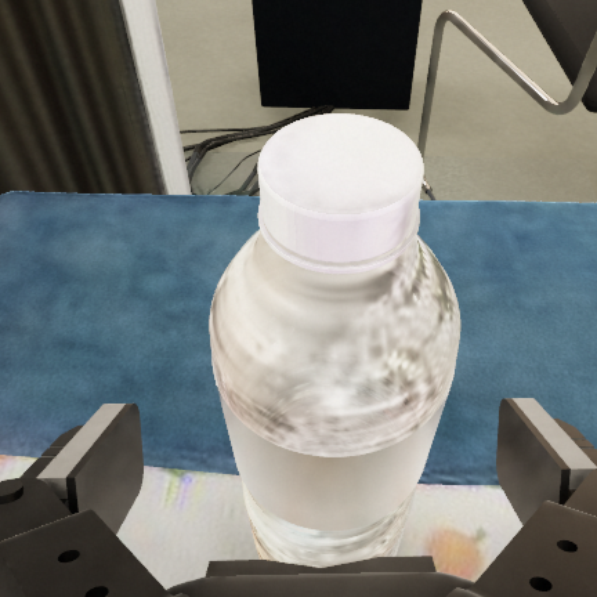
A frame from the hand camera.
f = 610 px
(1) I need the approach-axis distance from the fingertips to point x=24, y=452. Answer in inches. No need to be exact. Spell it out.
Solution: Six inches
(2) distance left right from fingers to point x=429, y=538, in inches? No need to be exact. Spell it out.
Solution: Two inches to the right
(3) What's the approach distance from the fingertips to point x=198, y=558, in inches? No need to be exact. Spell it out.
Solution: Four inches
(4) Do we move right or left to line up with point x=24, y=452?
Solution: Left
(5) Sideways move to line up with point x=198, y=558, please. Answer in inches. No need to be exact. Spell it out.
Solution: Two inches to the left
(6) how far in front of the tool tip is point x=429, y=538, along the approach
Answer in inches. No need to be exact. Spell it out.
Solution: Four inches
